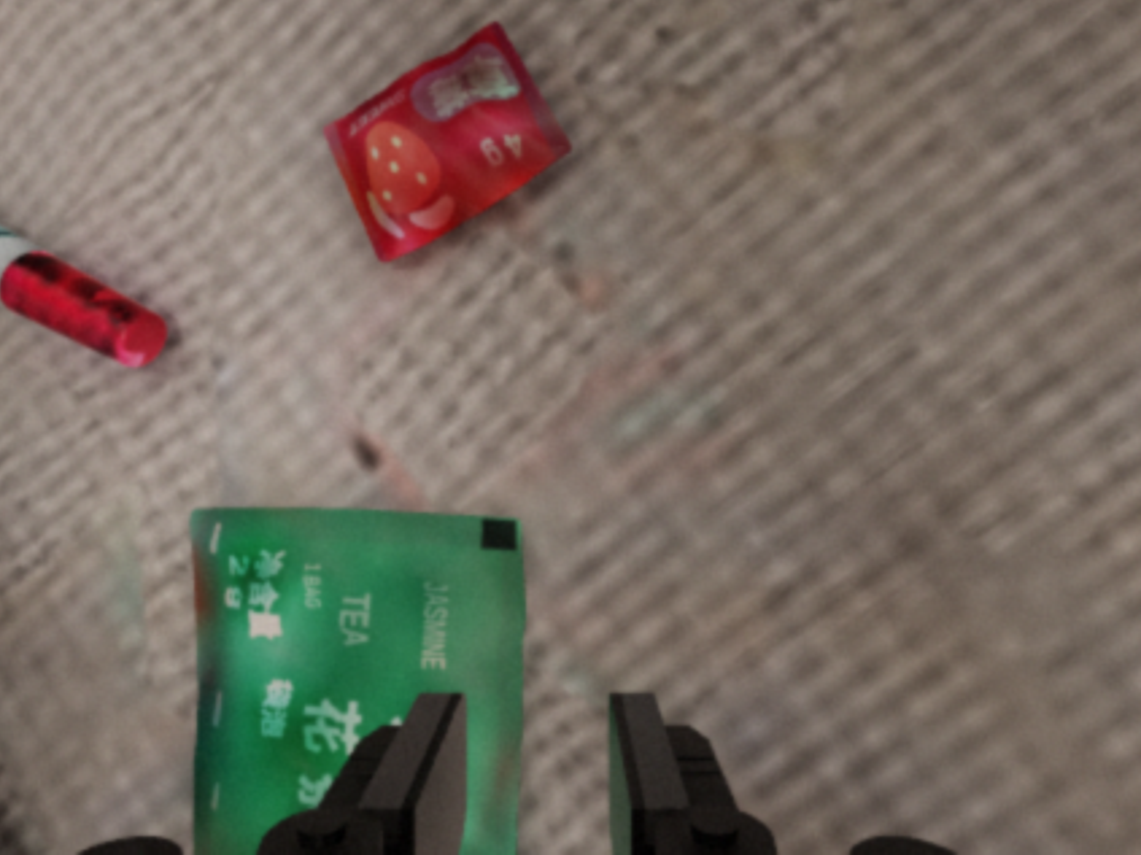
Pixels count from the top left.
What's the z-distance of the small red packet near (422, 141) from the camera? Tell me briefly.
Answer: Estimated at 20.4 cm.
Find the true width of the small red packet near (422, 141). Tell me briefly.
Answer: Approximately 5.5 cm.
